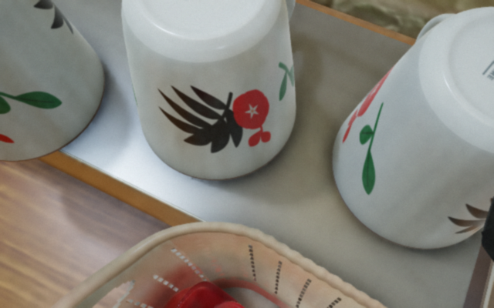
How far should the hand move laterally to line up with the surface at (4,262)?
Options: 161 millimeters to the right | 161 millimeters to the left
161 millimeters to the left
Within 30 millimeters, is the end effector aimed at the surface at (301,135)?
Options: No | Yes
No
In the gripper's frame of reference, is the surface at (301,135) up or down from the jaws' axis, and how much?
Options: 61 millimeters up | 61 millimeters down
61 millimeters down
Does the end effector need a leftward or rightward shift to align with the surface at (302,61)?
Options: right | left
right
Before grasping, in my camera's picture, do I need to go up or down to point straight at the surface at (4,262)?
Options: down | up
down
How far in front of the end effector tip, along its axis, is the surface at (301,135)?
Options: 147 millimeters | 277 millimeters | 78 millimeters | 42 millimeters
147 millimeters
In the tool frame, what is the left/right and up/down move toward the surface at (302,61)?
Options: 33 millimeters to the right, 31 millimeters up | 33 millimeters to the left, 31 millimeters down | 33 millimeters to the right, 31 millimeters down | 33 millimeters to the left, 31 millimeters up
33 millimeters to the right, 31 millimeters down
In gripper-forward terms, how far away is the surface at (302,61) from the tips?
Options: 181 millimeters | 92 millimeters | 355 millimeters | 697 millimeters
181 millimeters
